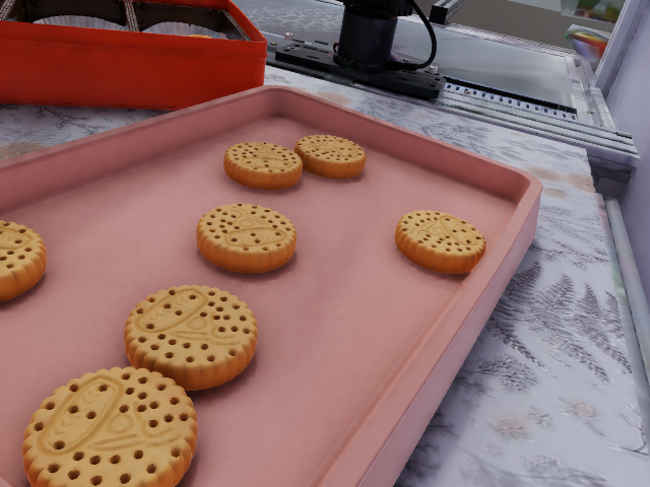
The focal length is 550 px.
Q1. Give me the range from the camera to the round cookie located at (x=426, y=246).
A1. 28.4 centimeters

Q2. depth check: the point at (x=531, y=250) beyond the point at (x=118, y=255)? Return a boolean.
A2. true

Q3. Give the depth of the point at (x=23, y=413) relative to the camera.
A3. 17.7 centimeters

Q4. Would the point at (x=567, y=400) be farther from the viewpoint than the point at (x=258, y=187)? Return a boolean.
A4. false

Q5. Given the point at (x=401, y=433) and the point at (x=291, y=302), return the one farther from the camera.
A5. the point at (x=291, y=302)

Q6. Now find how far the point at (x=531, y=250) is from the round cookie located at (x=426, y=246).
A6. 11.6 centimeters

